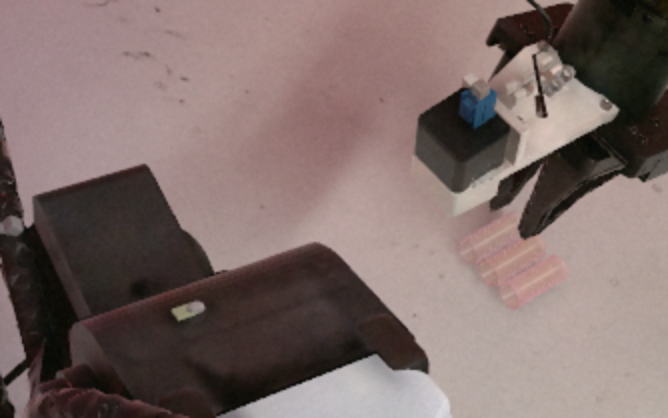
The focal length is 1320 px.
The actual distance between the spot at pixel (x=301, y=127) and the spot at pixel (x=117, y=387) is close to 44cm.
The Euclidean distance from the spot at pixel (x=285, y=335) to the spot at pixel (x=283, y=21) measures 49cm.
The spot at pixel (x=635, y=41) has a depth from the camera of 58cm.
Depth-wise, of the spot at pixel (x=285, y=335) and the spot at pixel (x=545, y=65), the nearer is the spot at pixel (x=285, y=335).
Out of the spot at pixel (x=283, y=21) and the spot at pixel (x=117, y=263), the one further from the camera is the spot at pixel (x=283, y=21).
distance from the spot at pixel (x=117, y=263) to the spot at pixel (x=545, y=65) is roughly 25cm
Of the spot at pixel (x=117, y=387) and the spot at pixel (x=301, y=127), nearest the camera position is the spot at pixel (x=117, y=387).
